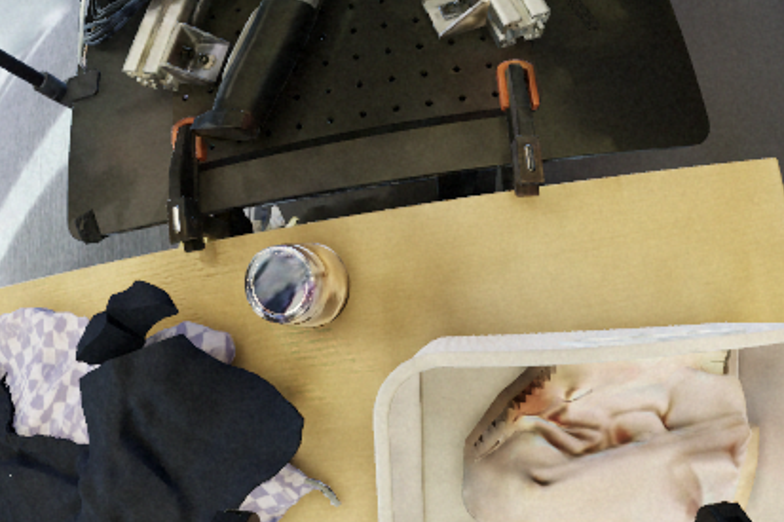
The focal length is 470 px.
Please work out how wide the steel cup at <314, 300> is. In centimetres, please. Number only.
5.3
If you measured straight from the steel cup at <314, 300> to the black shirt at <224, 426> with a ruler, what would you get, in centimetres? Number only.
10.9
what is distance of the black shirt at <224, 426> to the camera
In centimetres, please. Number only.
27.4
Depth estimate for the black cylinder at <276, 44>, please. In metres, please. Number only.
0.312
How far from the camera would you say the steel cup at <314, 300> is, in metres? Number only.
0.280
